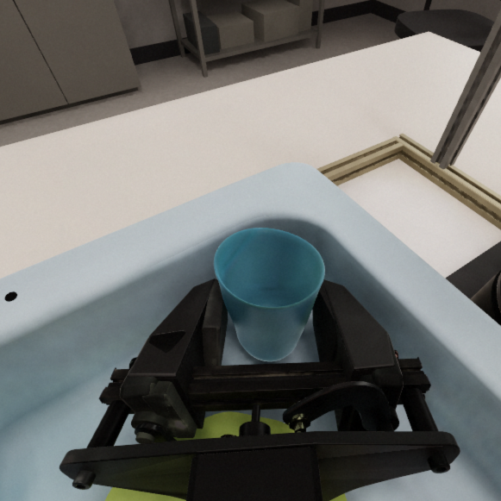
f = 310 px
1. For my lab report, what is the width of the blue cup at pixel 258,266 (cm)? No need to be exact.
3 cm
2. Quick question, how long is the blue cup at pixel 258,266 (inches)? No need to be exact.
2 in
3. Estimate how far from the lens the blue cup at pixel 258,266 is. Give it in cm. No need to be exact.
13 cm
